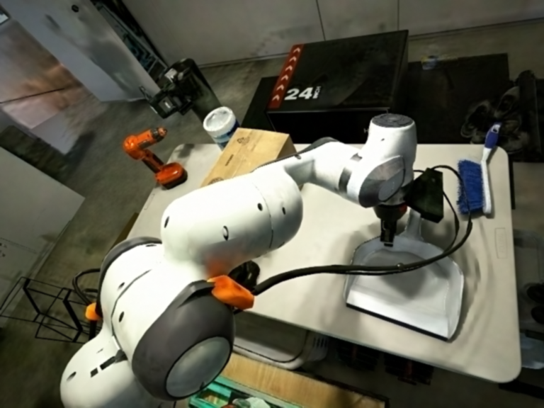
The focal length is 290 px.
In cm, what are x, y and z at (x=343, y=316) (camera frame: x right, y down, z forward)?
(18.1, 28.3, 73.8)

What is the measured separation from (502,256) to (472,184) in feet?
0.606

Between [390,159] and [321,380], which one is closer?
[390,159]

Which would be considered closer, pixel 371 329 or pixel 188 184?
pixel 371 329

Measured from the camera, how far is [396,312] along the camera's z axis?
690mm

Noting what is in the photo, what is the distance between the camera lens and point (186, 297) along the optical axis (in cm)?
28.3

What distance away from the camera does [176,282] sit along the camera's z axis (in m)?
0.304

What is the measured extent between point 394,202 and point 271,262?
0.417 metres

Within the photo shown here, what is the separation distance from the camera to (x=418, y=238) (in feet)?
2.329

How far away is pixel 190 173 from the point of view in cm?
120.1

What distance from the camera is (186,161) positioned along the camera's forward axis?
124.8cm

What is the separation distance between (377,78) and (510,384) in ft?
4.983

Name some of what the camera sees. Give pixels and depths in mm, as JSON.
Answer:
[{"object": "orange cordless drill", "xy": [173, 171], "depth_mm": 1142}]

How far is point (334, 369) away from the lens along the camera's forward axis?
56.57 inches

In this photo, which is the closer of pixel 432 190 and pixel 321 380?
pixel 432 190

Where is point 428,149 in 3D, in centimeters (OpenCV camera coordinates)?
(47.7, -16.5, 88.9)

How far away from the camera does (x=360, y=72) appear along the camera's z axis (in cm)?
168.3

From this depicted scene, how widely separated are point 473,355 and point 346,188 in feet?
1.522
